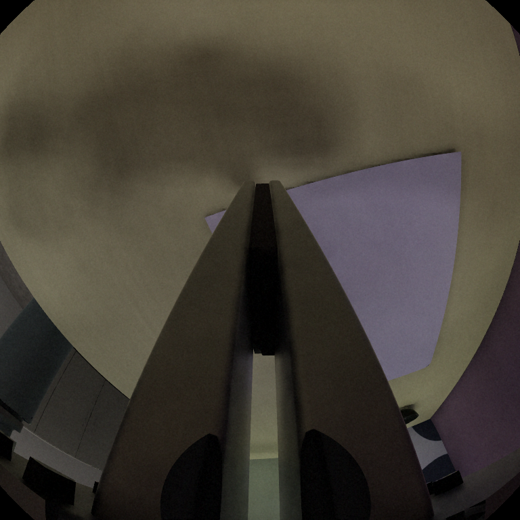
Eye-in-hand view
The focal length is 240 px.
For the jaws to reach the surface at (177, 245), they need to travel 63 mm left, 43 mm down and 64 mm forward.
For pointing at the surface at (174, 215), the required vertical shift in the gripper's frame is down.
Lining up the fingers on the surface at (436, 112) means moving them 123 mm right and 66 mm up.
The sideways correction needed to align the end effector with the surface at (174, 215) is 61 mm left.
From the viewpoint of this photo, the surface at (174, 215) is 155 mm away.
